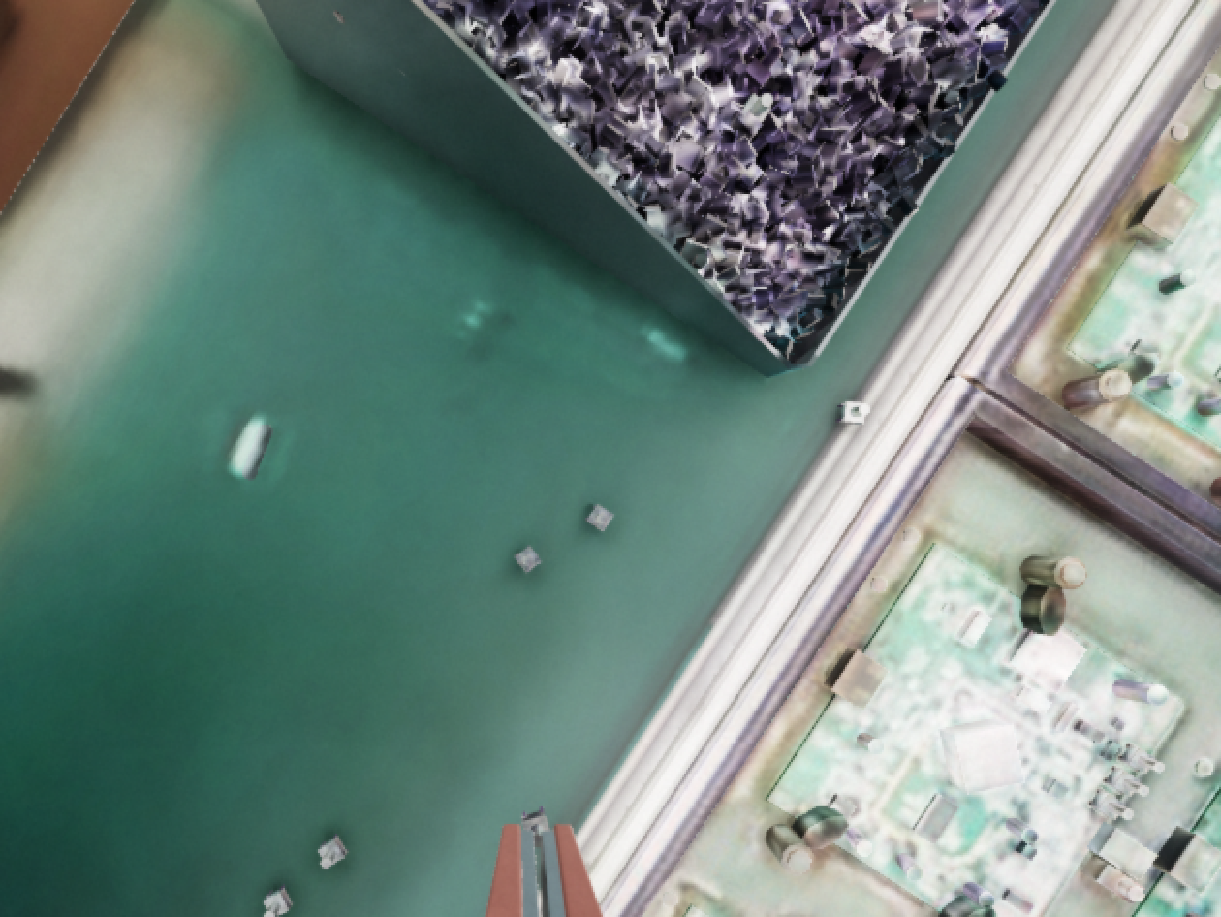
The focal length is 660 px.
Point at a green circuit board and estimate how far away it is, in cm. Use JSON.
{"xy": [946, 714], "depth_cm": 21.4}
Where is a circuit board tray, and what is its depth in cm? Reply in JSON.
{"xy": [956, 474], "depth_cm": 21.4}
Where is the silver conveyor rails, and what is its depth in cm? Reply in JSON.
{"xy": [1171, 4], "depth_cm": 20.4}
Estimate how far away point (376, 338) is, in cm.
21.0
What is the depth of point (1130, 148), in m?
0.20
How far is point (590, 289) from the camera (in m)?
0.21
